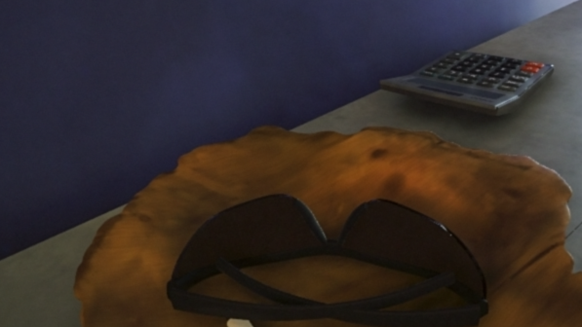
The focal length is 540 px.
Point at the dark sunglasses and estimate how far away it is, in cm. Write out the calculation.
Pixel: (291, 223)
Edge pixels: (182, 252), (481, 269)
Apparent span = √((481 − 182)² + (269 − 252)²) = 299 px
Real span ≈ 12.9 cm
Depth = focal length × real span / apparent span = 540 × 12.9 / 299 = 23.3 cm
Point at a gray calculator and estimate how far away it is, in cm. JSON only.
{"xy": [455, 84], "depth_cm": 45.7}
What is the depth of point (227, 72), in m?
0.41
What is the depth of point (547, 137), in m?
0.40
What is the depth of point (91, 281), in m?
0.23
